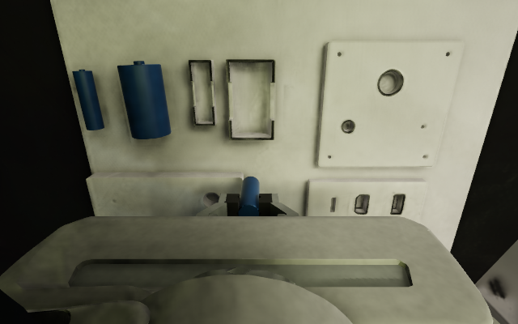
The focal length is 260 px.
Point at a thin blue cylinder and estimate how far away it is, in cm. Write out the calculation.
Location: (90, 94)
Edges: (81, 69), (96, 130)
Size in pixels = sqrt((96 - 81)^2 + (130 - 69)^2) = 63 px
Physical size ≈ 5.1 cm
Depth = focal length * physical size / size in pixels = 260 * 5.1 / 63 = 21.0 cm
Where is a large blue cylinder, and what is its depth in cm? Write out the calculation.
Location: (146, 99)
Edges: (138, 60), (153, 138)
Size in pixels = sqrt((153 - 138)^2 + (138 - 60)^2) = 79 px
Physical size ≈ 6.2 cm
Depth = focal length * physical size / size in pixels = 260 * 6.2 / 79 = 20.4 cm
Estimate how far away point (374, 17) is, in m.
0.216
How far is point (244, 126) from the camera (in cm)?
24.6
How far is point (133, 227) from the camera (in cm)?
14.0
